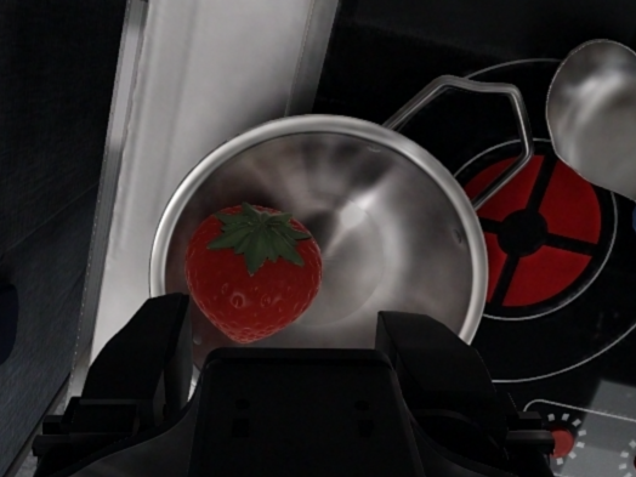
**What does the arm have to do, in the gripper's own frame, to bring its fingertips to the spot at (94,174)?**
Measured from the fingertips in the tool frame, the spot at (94,174) lies 14.4cm left, 7.1cm down and 37.1cm forward.

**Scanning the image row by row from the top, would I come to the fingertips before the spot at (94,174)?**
Nope.

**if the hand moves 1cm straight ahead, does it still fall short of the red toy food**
yep

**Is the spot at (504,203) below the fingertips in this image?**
Nope.

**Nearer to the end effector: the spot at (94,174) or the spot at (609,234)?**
The answer is the spot at (609,234).

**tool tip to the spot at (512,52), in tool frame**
6.8cm right, 6.2cm up and 6.3cm forward, relative to the hand.

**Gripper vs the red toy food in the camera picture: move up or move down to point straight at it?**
Needs to go up.

